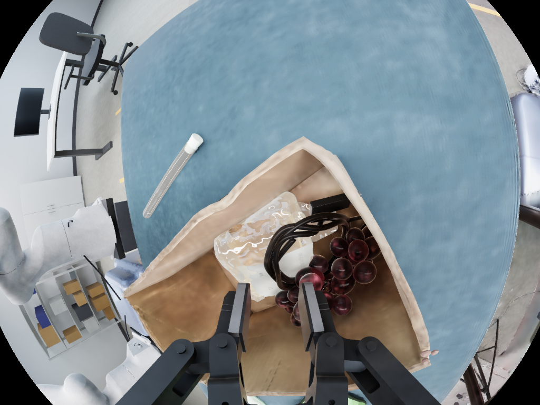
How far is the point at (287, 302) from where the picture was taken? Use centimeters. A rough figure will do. 18
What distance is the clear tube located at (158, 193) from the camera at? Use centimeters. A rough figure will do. 31
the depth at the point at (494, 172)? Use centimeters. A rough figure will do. 13
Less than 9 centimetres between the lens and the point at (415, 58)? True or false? false
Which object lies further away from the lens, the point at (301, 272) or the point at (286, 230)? point at (301, 272)
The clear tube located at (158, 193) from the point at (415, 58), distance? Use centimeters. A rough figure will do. 42
